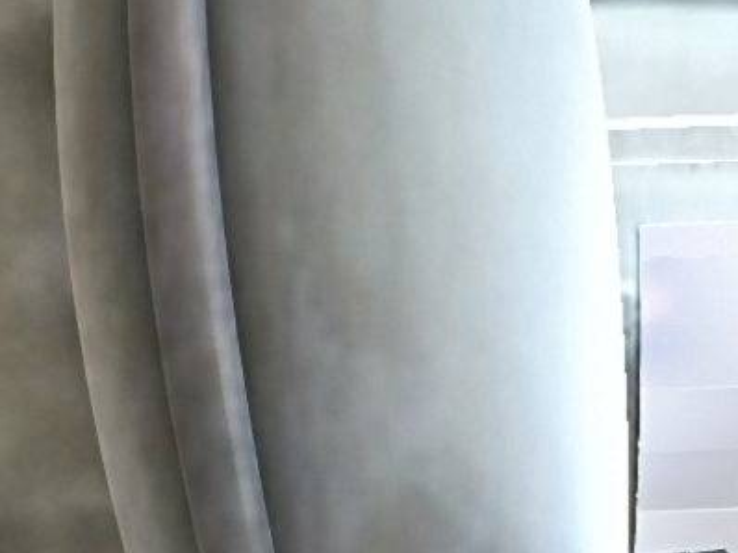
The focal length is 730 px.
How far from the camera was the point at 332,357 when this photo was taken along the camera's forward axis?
5.9cm

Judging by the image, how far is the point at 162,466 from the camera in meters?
0.062

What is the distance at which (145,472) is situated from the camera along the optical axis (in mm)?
64

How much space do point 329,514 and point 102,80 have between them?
0.042 meters

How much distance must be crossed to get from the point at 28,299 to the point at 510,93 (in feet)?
0.517

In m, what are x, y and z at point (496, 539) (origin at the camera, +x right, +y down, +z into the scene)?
(0.013, 0.027, 0.072)

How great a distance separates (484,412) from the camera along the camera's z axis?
7.1 centimetres

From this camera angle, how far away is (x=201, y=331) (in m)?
0.054

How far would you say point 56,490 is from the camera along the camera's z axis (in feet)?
0.640

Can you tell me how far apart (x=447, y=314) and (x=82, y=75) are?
0.040 meters

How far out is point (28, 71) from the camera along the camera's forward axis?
18.2 cm

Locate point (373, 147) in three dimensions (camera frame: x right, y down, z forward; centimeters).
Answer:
(0.0, -1.1, 6.1)

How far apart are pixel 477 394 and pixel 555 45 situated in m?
0.049

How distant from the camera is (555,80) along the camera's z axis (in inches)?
3.51

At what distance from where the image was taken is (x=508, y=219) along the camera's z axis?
7.5 centimetres

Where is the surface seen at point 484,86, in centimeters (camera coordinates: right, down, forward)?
(1.2, -1.9, 7.2)

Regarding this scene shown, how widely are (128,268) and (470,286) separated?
0.031 meters

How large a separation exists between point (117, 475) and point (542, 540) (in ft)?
0.157
